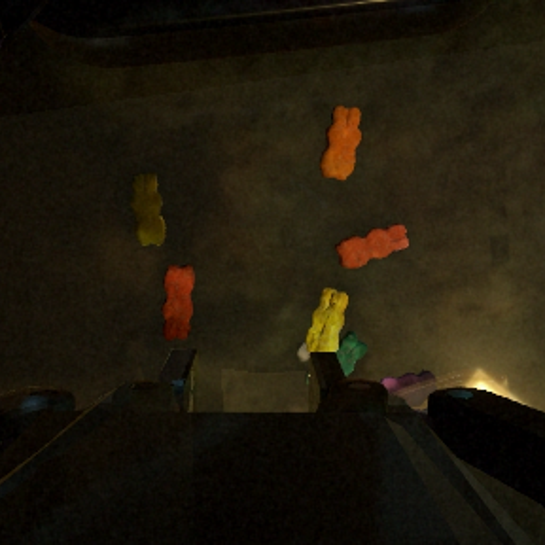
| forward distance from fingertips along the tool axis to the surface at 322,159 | 11.2 cm |
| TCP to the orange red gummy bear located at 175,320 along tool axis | 10.8 cm |
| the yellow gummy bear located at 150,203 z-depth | 30.1 cm |
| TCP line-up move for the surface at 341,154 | Right 3.2 cm, up 6.5 cm |
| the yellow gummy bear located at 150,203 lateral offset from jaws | Left 4.3 cm |
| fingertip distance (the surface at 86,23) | 14.5 cm |
